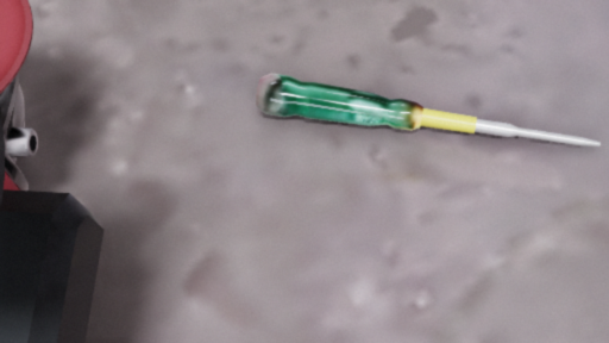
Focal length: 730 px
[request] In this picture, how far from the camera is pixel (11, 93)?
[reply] 12.1 inches
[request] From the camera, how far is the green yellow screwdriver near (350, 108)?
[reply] 14.5 inches
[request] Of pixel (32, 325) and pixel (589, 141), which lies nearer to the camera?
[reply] pixel (32, 325)
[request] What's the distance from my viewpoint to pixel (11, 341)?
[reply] 7.5 inches
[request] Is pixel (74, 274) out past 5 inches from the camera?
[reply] yes
